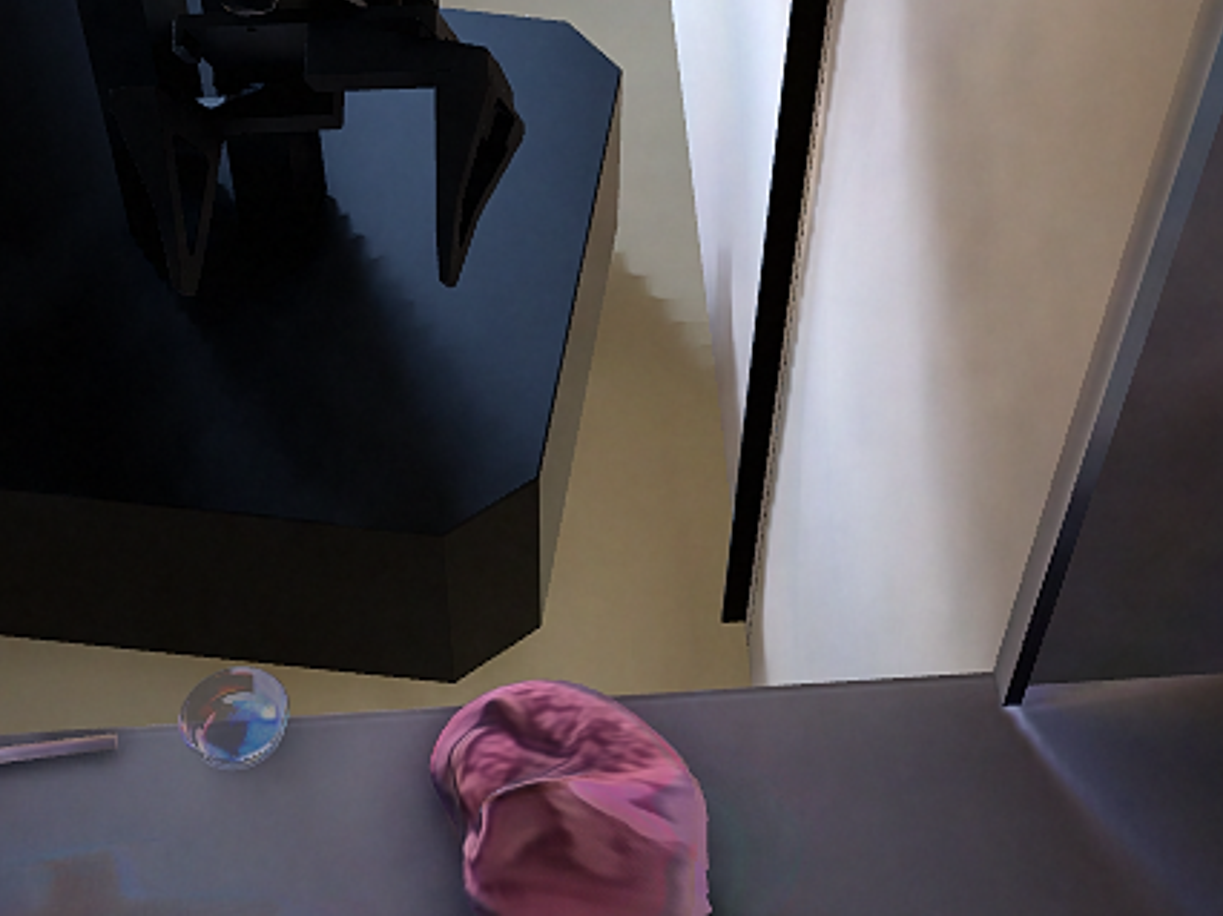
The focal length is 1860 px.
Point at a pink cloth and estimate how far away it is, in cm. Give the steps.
Position in the image: (538, 762)
Edges: (439, 798), (702, 798)
Size in pixels = 702 − 439 = 263 px
Physical size ≈ 9.8 cm
Depth = focal length × physical size / size in pixels = 1860 × 9.8 / 263 = 69.3 cm
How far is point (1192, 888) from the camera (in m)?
0.704
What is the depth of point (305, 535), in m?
1.389
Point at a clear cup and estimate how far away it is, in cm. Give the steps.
Position in the image: (242, 713)
Edges: (196, 754), (275, 676)
Size in pixels = √((275 − 196)² + (754 − 676)²) = 111 px
Physical size ≈ 4.0 cm
Depth = focal length × physical size / size in pixels = 1860 × 4.0 / 111 = 67.0 cm
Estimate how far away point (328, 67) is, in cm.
69.9
